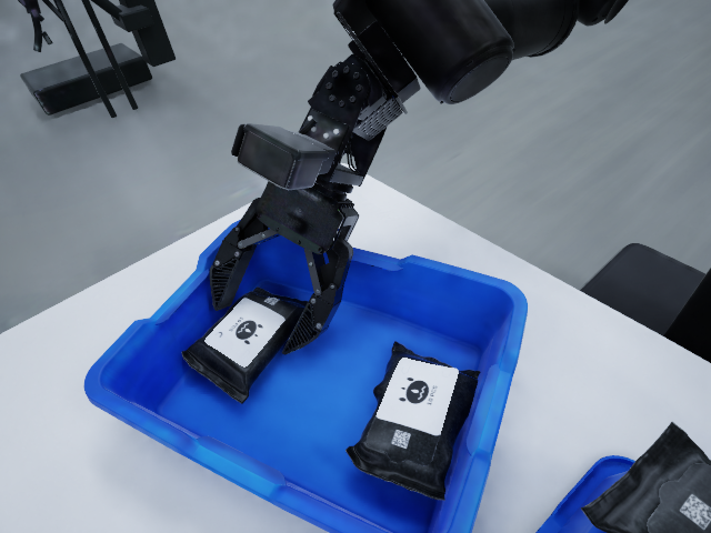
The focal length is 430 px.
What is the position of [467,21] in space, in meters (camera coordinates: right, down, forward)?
(0.084, -0.184, 0.325)

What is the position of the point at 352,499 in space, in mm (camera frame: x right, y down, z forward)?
(-2, 185, 345)

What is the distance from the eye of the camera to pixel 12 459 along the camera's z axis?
39.5 centimetres

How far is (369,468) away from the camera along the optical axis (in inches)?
13.13

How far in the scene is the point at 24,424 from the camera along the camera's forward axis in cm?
41.8

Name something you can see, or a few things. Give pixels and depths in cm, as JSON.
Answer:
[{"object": "black package", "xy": [246, 350], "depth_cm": 41.9}]

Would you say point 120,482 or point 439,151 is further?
point 439,151

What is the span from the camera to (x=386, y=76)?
1.200 feet

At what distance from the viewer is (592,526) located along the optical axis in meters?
0.264

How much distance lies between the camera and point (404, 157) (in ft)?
6.811

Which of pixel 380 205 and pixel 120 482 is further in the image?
pixel 380 205

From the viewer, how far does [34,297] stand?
5.329 ft

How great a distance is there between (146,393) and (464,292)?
0.310 meters

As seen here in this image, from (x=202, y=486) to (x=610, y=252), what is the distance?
1571 millimetres

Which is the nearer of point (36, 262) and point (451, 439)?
point (451, 439)

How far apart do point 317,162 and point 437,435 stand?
22.5 centimetres

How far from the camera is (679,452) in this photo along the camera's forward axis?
0.250 m

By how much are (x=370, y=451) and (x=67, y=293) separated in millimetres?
1684
